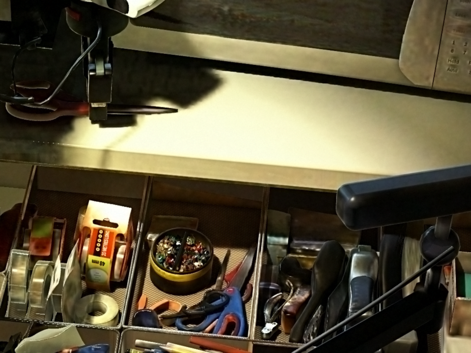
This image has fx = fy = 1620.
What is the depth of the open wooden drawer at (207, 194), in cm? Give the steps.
True span ≈ 12.8 cm
Edges: (152, 189), (247, 199)
Span in pixels = √((247 − 152)² + (199 − 189)²) = 96 px
Depth = focal length × true span ÷ span in pixels = 1620 × 12.8 ÷ 96 = 216.0 cm
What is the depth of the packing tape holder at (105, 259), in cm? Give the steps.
True span ≈ 11.1 cm
Edges: (97, 289), (112, 204)
Span in pixels = √((112 − 97)² + (289 − 204)²) = 86 px
Depth = focal length × true span ÷ span in pixels = 1620 × 11.1 ÷ 86 = 209.1 cm
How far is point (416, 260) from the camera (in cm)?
201.9
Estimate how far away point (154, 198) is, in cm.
218.6
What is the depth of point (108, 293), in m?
2.039
